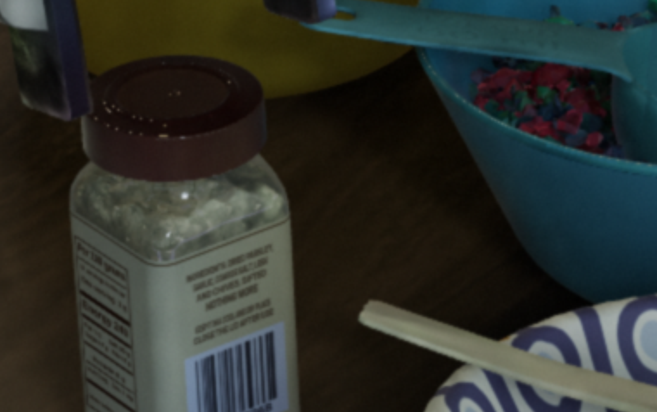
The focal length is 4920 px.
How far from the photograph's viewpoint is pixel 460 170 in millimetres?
1381

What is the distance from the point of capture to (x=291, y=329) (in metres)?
1.216

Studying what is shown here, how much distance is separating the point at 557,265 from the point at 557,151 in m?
0.058

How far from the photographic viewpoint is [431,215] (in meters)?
1.358

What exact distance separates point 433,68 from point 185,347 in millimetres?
130

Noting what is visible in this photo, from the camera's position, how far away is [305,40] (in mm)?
1395

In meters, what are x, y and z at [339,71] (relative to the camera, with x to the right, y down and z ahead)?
(0.003, -0.038, 1.413)

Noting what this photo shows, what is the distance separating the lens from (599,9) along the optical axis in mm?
1376

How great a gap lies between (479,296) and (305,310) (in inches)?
1.85

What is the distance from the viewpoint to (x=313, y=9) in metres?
1.197

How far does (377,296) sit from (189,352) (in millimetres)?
131

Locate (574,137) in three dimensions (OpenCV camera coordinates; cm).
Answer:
(6.5, -1.8, 130.8)

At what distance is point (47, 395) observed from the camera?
1279 mm

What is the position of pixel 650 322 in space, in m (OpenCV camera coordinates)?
(0.081, 0.029, 1.229)

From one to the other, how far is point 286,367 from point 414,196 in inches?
6.27

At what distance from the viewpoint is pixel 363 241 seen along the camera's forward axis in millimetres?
1347

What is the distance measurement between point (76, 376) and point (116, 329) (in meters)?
0.082

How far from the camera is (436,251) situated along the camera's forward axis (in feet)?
4.396
